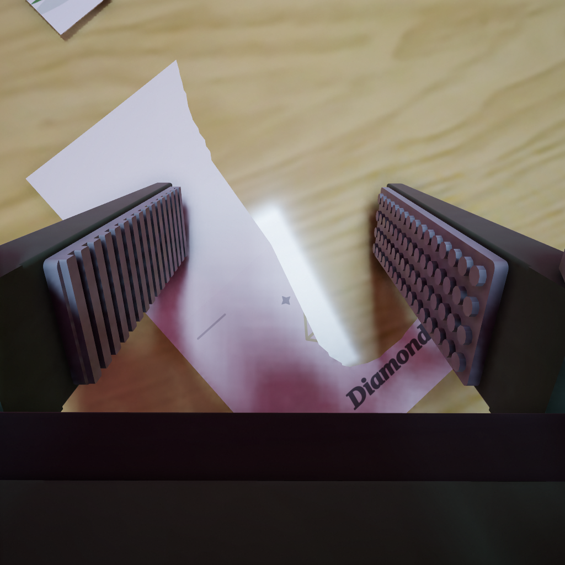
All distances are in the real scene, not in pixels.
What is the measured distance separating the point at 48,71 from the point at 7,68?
0.046 ft

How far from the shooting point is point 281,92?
130 mm

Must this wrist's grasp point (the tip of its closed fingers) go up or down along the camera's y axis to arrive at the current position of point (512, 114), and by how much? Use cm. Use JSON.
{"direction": "up", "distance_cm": 3.7}

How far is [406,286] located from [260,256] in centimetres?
5.3

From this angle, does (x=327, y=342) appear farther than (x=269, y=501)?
Yes

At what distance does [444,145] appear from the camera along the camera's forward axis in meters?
0.129

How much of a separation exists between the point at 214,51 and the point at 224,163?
0.040m

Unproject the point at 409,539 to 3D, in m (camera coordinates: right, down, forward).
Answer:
(0.006, 0.012, 0.017)

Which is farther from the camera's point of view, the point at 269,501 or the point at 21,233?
the point at 21,233

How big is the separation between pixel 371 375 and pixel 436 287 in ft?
0.189

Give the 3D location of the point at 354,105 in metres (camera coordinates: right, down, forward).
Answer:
(0.025, -0.061, 0.130)

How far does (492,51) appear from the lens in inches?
5.18

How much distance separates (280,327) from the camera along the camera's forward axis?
0.407ft

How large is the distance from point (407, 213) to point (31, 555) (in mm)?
88

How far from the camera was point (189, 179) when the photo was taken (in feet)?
0.419

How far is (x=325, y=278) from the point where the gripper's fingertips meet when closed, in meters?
0.025

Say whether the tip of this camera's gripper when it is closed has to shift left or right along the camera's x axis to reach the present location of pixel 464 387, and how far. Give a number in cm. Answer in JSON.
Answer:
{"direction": "right", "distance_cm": 6.0}

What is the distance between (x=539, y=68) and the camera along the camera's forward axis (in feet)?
0.430

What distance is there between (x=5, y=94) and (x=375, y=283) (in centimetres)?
14.2

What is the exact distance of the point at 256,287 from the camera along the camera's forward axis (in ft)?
0.410

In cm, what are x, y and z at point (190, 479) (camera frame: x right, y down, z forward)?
(-0.5, 1.1, 2.0)

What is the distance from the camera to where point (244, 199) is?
127 millimetres

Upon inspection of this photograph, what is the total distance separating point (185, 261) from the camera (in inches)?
4.93

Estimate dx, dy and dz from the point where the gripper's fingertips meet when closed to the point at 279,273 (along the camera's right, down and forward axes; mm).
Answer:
(0, 17, 4)
